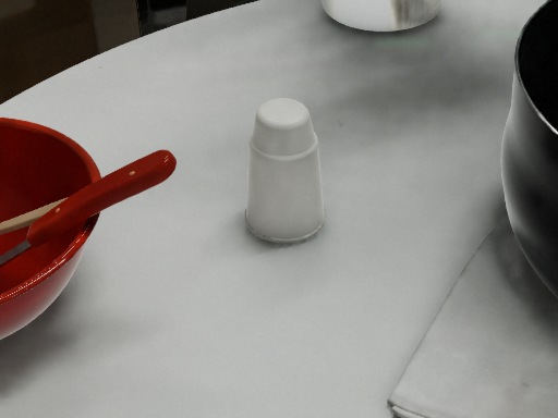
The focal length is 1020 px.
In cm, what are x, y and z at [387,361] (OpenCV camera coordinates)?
(5.1, 7.2, 48.1)

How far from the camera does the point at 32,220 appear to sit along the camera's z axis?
50.3 centimetres

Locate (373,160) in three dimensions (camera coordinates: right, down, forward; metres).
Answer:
(0.056, -0.029, 0.608)

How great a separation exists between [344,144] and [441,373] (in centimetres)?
19.6

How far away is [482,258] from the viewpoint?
52.8cm

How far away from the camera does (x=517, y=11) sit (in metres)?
0.749

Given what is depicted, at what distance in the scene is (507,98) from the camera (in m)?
0.657

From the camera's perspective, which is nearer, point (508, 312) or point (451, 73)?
point (508, 312)

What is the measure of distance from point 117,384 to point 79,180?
113mm

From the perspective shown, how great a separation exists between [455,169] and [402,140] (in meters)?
0.041

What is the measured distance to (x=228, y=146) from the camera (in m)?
0.625

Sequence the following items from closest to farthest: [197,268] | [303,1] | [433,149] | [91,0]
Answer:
[197,268], [433,149], [303,1], [91,0]

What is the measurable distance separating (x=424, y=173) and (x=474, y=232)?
5.8cm

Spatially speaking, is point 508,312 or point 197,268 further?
point 197,268

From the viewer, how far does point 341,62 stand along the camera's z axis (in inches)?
27.52

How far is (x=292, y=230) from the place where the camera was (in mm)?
546

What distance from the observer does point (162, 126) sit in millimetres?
644
